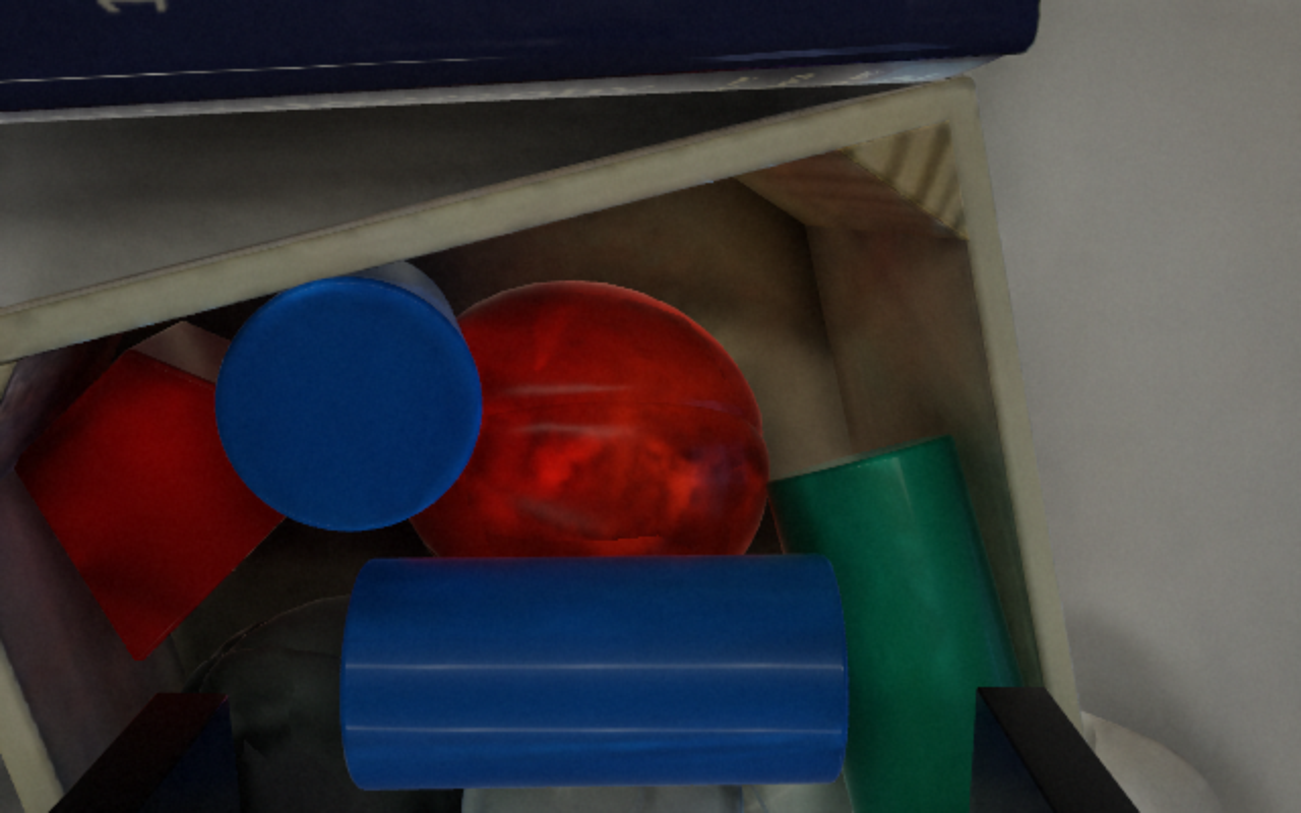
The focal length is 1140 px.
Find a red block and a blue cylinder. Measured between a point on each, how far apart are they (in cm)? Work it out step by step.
Red block: at (125, 446), depth ≈ 14.5 cm
Blue cylinder: at (421, 641), depth ≈ 13.4 cm
Offset across the image ≈ 4.6 cm
Depth offset = 14.5 − 13.4 = 1.1 cm
Straight-line distance = √(offset across the image² + depth offset²) = √(4.6² + 1.1²) = 4.7 cm
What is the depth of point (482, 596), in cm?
13.8
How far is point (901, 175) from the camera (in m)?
0.139
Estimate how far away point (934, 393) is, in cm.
16.5
